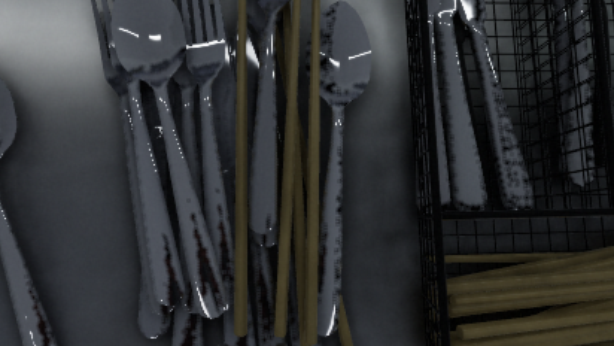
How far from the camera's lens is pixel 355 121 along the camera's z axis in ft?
0.71

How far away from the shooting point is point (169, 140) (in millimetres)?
171

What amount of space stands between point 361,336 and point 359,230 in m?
0.06

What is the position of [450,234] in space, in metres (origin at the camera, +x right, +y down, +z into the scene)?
(0.081, 0.038, 0.211)

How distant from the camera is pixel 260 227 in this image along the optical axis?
0.18 m

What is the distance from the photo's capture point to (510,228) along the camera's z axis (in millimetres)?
225

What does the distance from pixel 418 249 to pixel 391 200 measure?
0.03 meters

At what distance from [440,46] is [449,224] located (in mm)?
105

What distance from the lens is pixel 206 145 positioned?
17.6cm

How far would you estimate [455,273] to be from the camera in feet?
0.68

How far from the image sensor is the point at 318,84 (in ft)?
0.65

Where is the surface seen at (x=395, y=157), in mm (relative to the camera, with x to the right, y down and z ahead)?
(50, -7, 218)

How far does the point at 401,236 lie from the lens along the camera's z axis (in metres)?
0.21
